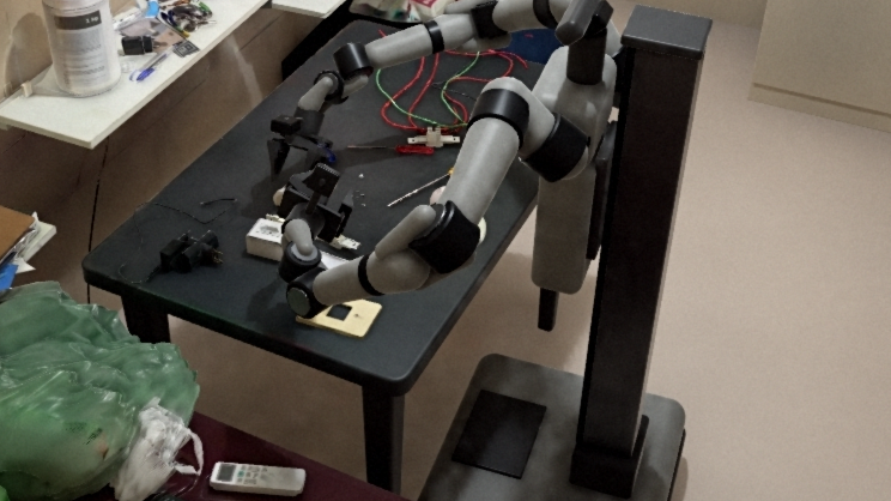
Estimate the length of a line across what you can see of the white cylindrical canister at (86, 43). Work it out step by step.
Physical size ≈ 12.1 cm
Endpoints: (50, 49), (114, 39)
Size in the image = √((114 - 50)² + (49 - 39)²) = 65 px
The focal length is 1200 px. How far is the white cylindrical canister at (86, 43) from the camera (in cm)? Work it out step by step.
Depth = focal length × physical size / size in the image = 1200 × 12.1 / 65 = 223.4 cm
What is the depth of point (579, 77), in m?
1.938
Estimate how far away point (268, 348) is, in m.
1.996
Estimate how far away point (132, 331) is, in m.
2.205
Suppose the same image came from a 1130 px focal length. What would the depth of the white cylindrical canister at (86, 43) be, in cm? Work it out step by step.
Depth = focal length × physical size / size in the image = 1130 × 12.1 / 65 = 210.4 cm
